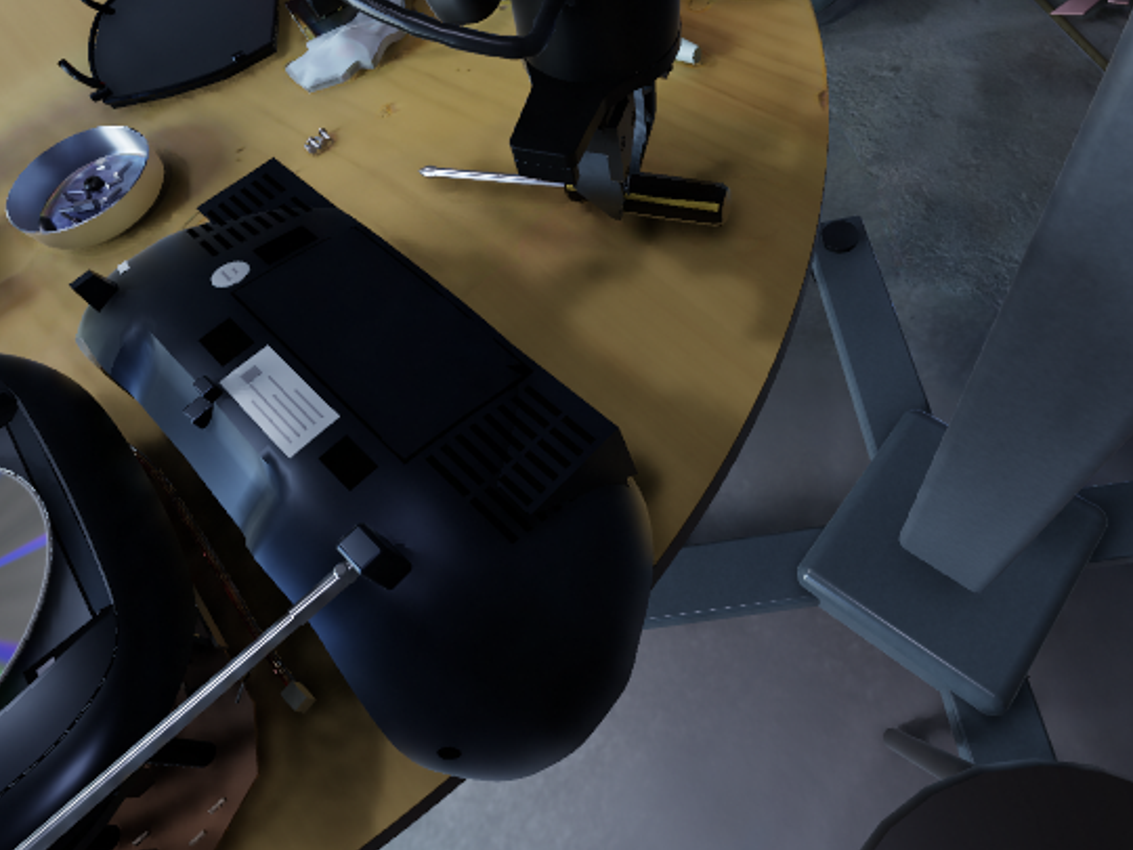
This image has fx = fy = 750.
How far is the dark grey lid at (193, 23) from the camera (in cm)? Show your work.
True span ≈ 14.4 cm
Edge pixels: (88, 50), (278, 3)
Apparent span = √((278 − 88)² + (50 − 3)²) = 196 px
Distance from the camera = focal length × true span / apparent span = 750 × 14.4 / 196 = 55.1 cm
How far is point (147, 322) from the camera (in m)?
0.277
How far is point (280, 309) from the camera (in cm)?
27.1
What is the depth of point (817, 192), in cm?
39.0
